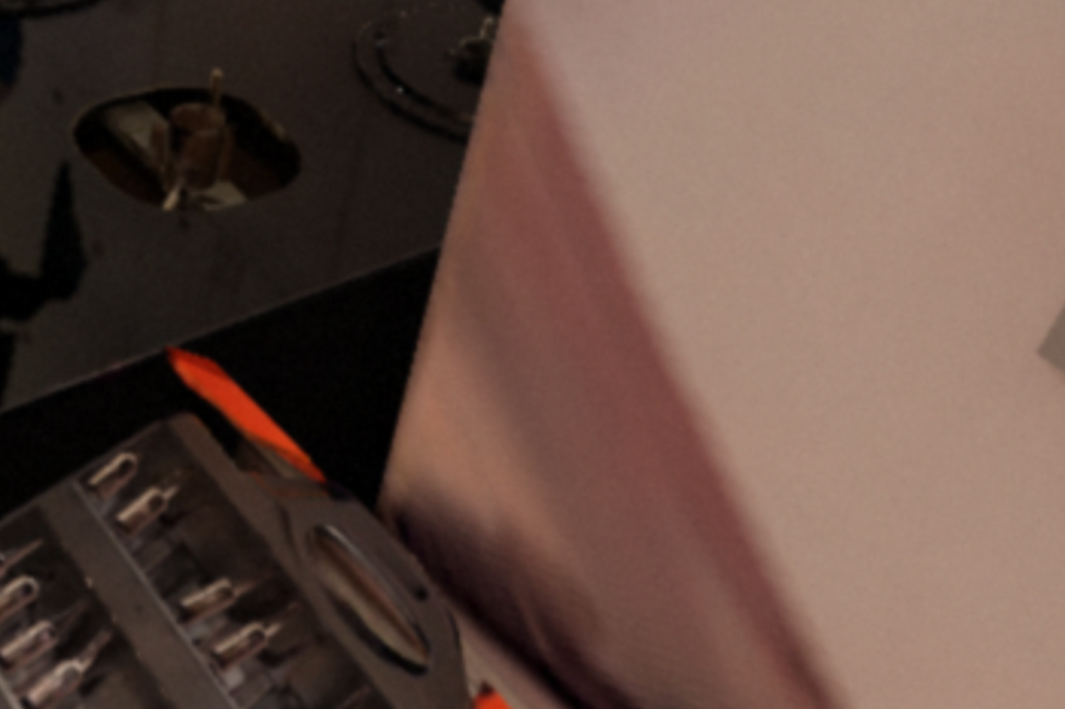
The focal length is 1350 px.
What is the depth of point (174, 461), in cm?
55.0
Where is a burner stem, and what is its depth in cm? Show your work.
Position in the image: (184, 150)
Endpoints: (176, 106), (222, 182)
Apparent span = √((222 - 176)² + (182 - 106)²) = 89 px
Real span ≈ 4.7 cm
Depth = focal length · real span / apparent span = 1350 · 4.7 / 89 = 71.3 cm
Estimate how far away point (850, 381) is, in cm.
37.7
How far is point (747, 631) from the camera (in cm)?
43.1
